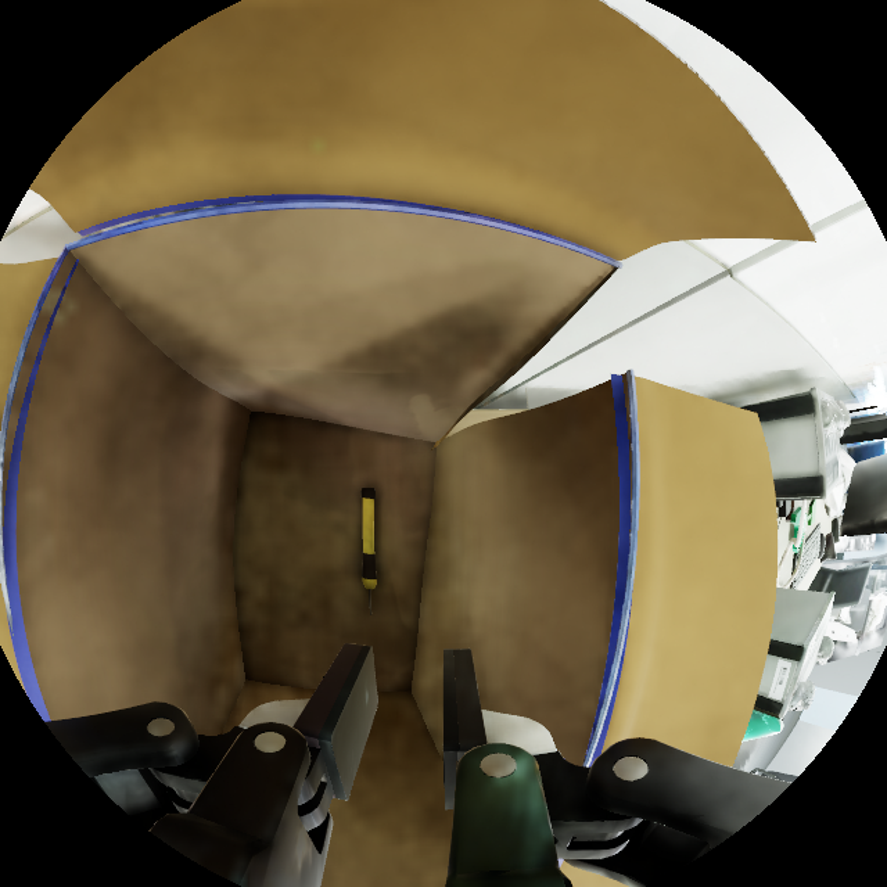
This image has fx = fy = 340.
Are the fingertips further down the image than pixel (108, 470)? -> yes
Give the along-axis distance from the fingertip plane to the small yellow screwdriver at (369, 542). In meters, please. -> 0.182 meters
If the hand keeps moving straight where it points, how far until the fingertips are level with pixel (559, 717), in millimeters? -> 12 millimeters
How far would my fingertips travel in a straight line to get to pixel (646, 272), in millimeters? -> 185 millimeters
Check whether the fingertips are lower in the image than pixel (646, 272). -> yes
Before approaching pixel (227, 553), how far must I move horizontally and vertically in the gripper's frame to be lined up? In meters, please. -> left 0.160 meters, down 0.011 meters
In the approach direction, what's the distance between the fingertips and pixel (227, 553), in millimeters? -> 144 millimeters
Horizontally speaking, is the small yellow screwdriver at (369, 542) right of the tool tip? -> no
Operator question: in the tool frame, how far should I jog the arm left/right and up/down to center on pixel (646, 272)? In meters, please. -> right 0.105 meters, up 0.147 meters
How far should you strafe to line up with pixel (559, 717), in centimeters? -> right 4.9 centimeters
